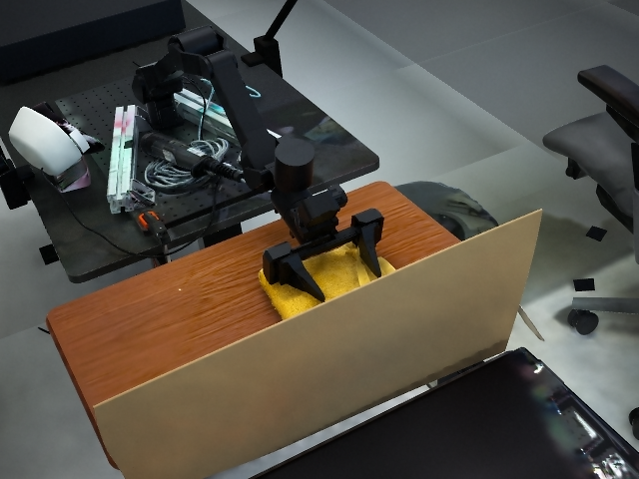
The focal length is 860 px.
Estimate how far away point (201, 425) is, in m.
1.04
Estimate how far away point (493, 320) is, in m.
1.22
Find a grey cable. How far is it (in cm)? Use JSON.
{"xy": [157, 164], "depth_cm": 161.3}
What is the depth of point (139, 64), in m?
2.05
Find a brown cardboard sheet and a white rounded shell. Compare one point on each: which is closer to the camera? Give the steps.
Brown cardboard sheet: pixel (294, 354), depth ≈ 102.2 cm
White rounded shell: pixel (66, 144), depth ≈ 150.4 cm
Compare the depths: 102.2 < 150.4
Closer to the camera: brown cardboard sheet
